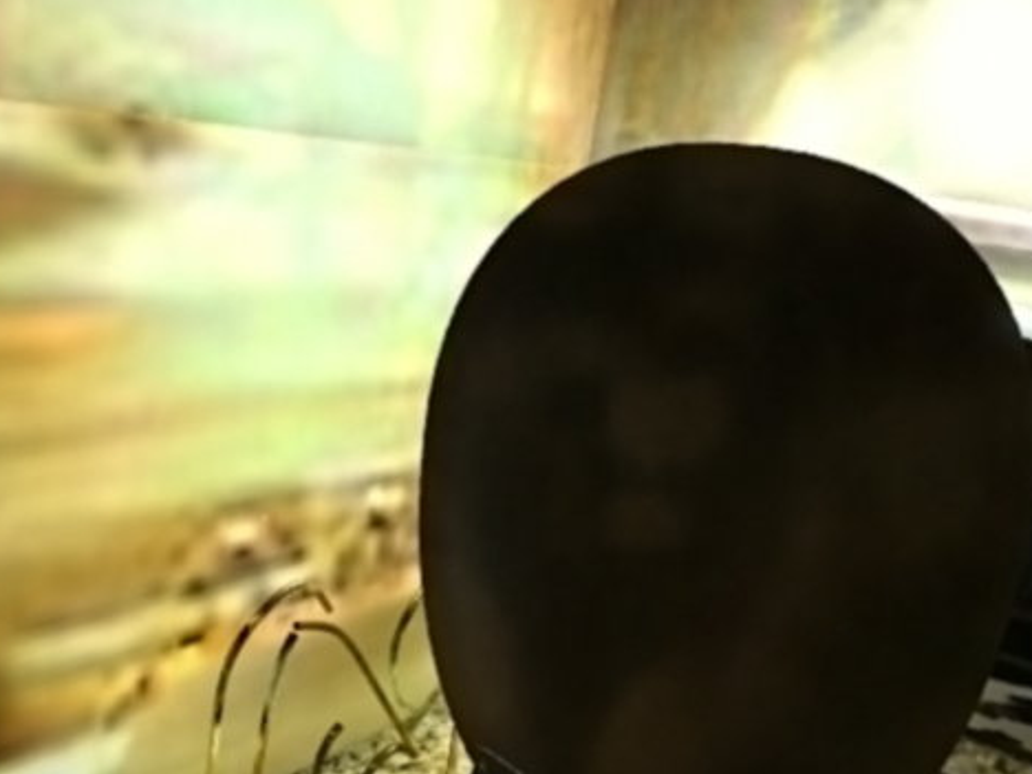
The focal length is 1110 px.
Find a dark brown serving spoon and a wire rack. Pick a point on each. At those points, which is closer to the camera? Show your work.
Dark brown serving spoon: at (755, 450), depth ≈ 13.8 cm
Wire rack: at (212, 750), depth ≈ 41.0 cm
Depths: 13.8 < 41.0
Answer: dark brown serving spoon
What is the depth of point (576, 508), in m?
0.145
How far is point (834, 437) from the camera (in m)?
0.133
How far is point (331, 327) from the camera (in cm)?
54.4
